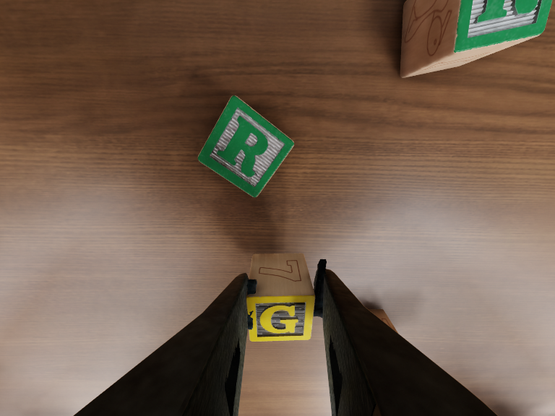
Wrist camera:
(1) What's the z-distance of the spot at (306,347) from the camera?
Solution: roughly 16.5cm
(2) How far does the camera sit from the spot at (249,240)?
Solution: roughly 12.5cm
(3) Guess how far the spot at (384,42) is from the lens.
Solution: roughly 8.7cm
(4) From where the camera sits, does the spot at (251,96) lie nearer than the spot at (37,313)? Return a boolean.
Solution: true
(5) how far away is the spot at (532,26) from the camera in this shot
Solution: roughly 6.2cm
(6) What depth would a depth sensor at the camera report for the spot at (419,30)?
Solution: roughly 7.6cm
